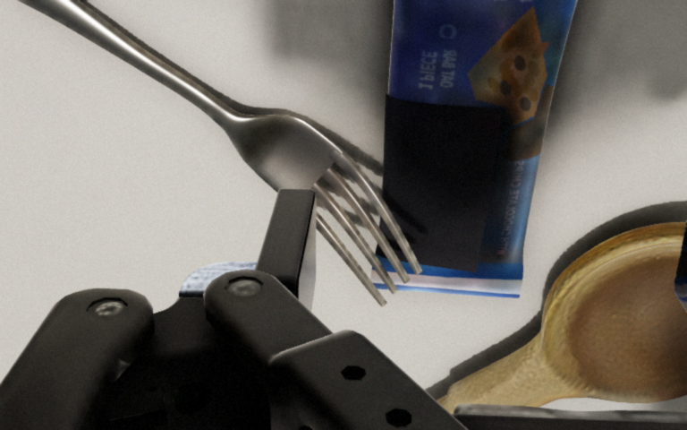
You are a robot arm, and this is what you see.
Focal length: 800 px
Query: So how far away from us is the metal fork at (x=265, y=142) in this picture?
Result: approximately 23.7 cm
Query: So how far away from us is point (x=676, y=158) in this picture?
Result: approximately 23.4 cm
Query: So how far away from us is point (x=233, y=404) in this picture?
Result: approximately 11.8 cm
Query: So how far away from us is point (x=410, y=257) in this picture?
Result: approximately 22.7 cm
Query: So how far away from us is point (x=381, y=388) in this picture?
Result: approximately 8.9 cm
